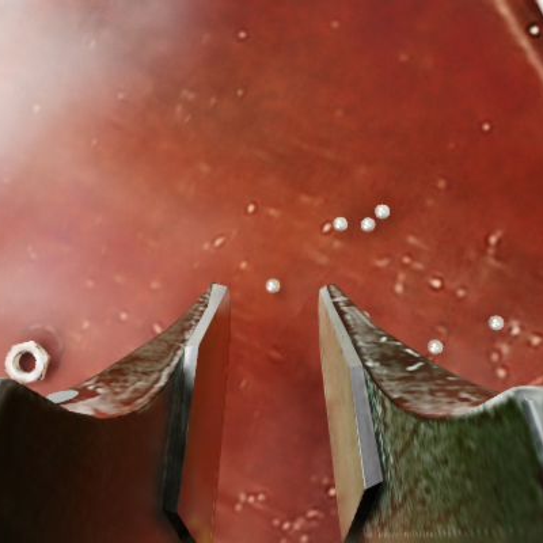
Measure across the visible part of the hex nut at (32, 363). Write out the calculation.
Physical size ≈ 1.3 cm
Opposite edges: (8, 355), (46, 368)
Size in pixels = √((46 - 8)² + (368 - 355)²) = 40 px
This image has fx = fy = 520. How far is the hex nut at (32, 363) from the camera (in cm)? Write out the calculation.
Depth = focal length × physical size / size in pixels = 520 × 1.3 / 40 = 16.9 cm
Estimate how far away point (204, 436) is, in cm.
10.3
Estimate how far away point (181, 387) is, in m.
0.091
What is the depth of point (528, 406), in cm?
3.2
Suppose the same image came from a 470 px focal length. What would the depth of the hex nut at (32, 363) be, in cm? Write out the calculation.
Depth = focal length × physical size / size in pixels = 470 × 1.3 / 40 = 15.3 cm
